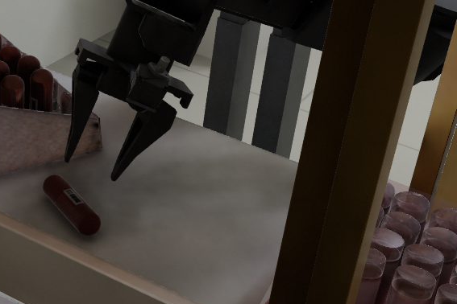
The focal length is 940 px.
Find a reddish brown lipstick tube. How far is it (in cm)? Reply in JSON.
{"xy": [77, 218], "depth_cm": 78.8}
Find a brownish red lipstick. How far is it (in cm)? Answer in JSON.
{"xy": [44, 83], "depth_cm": 86.2}
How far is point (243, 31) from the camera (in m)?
1.507
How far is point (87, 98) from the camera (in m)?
0.782
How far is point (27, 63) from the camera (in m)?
0.882
